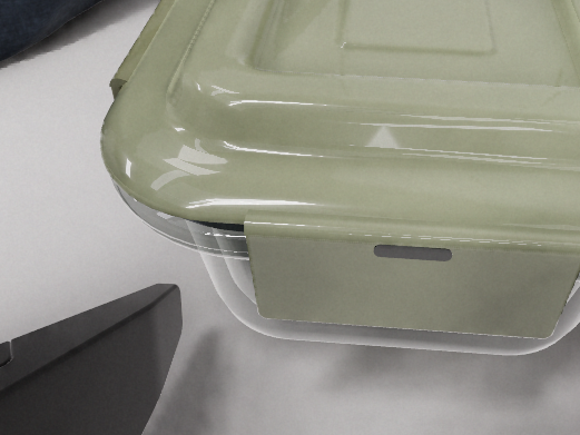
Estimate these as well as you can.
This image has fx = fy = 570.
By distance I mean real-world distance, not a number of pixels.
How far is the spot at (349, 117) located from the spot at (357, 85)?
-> 0.6 cm
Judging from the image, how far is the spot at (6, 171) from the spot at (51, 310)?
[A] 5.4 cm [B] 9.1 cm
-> [A]
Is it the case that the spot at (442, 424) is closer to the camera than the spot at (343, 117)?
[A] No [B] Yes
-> [A]
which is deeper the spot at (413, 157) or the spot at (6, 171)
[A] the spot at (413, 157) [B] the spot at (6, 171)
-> [B]
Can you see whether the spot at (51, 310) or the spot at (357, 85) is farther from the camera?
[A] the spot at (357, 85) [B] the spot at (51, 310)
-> [B]
